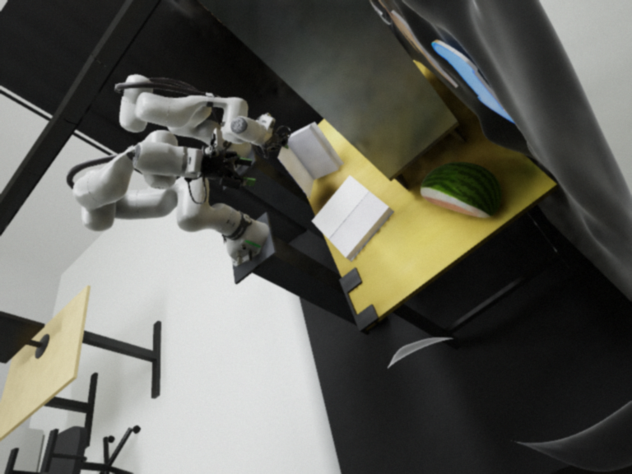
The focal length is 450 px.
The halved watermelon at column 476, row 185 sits 5 ft from the camera.
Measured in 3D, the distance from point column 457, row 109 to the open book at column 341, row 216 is 2 ft.
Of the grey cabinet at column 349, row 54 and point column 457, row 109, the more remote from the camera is point column 457, row 109.
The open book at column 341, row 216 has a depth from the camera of 6 ft.
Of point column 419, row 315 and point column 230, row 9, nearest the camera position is point column 230, row 9.
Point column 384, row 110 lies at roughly 5 ft from the camera.
